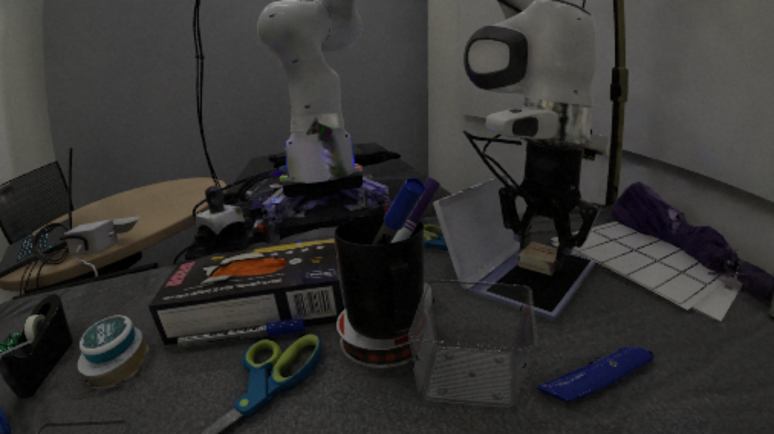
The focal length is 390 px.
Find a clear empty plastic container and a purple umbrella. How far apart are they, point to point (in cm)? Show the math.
Clear empty plastic container: at (471, 324), depth ≈ 38.6 cm
Purple umbrella: at (699, 242), depth ≈ 56.9 cm
Difference across the image ≈ 44.0 cm
Depth difference = 56.9 - 38.6 = 18.3 cm
Total distance = sqrt(difference across the image^2 + depth difference^2) = sqrt(44.0^2 + 18.3^2) = 47.7 cm
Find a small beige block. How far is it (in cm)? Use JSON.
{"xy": [543, 255], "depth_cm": 51.7}
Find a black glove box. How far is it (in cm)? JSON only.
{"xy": [190, 307], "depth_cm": 38.3}
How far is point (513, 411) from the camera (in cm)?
32.1
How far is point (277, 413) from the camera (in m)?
0.313
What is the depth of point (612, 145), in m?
0.763
